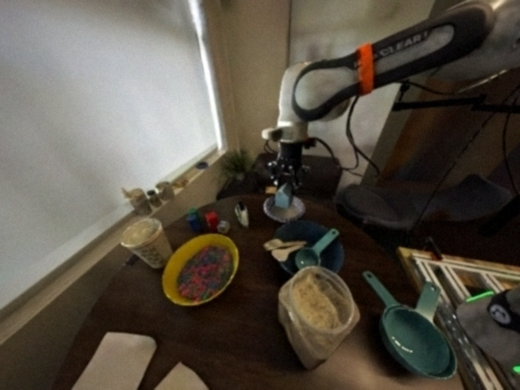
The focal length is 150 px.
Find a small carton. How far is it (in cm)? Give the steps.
Position in the image: (286, 201)
Opposite edges: (284, 184), (284, 207)
Span in pixels = 207 - 184 = 23 px
Real span ~ 8.2 cm
Distance = focal length * real span / span in pixels = 150 * 8.2 / 23 = 53.5 cm
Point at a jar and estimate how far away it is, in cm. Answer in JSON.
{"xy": [320, 322], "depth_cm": 22.0}
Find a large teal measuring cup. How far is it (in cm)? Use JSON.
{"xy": [387, 298], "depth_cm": 30.0}
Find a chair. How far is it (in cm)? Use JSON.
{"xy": [404, 205], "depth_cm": 151.5}
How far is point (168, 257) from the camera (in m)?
0.443
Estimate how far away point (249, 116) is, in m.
1.743
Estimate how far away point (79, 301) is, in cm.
62.8
